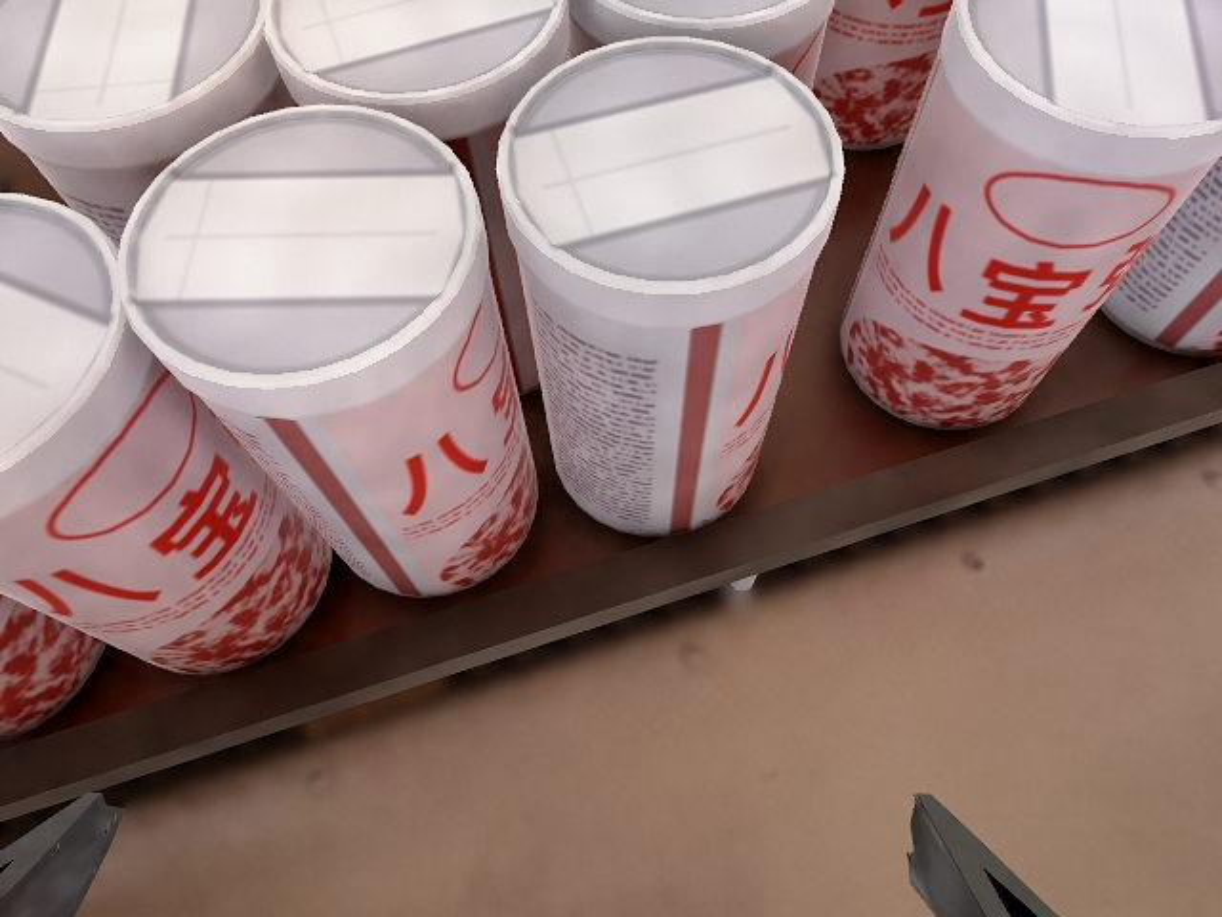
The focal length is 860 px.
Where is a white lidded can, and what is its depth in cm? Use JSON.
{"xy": [373, 425], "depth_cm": 16.0}
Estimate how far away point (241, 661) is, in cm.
23.6
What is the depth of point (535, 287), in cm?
17.1
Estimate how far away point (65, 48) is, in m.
0.181
